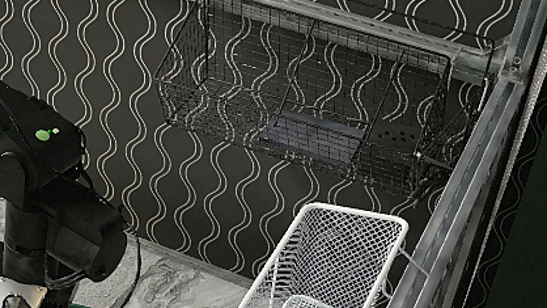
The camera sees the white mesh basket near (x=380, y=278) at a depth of 92cm.
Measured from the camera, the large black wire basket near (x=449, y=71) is 131cm away.
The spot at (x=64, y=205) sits 111cm from the camera.
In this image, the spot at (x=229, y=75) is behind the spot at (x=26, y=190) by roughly 36cm.
